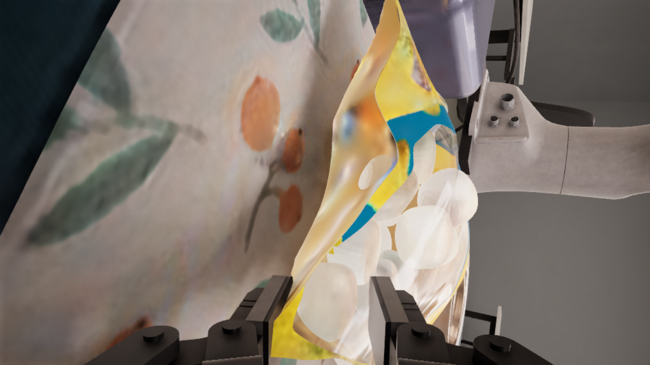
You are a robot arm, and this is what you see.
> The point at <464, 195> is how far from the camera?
7.6 in
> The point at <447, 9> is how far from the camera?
17.3 in
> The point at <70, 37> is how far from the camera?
3.8 in
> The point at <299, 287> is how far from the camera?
5.3 in
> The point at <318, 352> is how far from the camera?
5.2 in
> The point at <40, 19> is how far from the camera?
3.6 in
